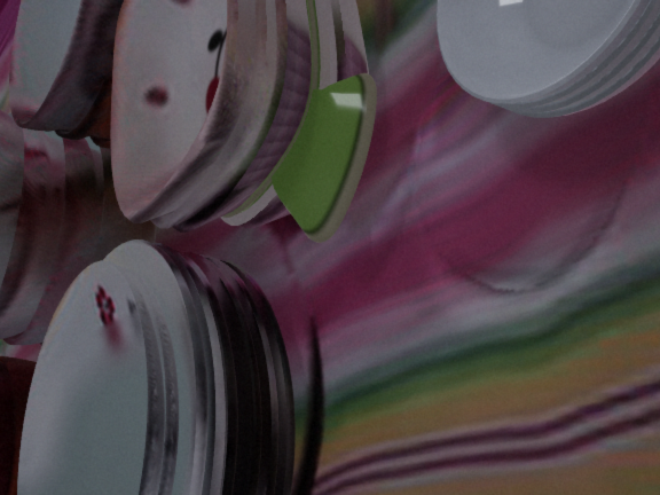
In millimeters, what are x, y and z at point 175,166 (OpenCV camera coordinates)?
(-63, -33, 335)

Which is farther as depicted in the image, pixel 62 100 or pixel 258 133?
pixel 62 100

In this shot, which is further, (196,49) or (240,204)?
(196,49)

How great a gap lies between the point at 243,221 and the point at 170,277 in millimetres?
48

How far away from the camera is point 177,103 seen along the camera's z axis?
35.1 cm

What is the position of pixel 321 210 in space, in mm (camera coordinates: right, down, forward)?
(-3, -13, 284)

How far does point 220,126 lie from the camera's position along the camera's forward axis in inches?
10.50

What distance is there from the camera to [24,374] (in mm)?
479

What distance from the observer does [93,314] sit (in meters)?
0.384

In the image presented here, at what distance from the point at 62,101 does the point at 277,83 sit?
0.158 meters

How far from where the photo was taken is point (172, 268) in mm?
327

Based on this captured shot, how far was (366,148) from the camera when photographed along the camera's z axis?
275 millimetres

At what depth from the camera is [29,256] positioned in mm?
418

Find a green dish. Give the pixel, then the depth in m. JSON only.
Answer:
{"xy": [325, 132], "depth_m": 0.280}

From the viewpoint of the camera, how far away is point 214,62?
340 mm

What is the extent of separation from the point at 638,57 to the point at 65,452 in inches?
12.47

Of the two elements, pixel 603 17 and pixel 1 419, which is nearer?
pixel 603 17

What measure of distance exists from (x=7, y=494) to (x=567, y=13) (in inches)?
14.75
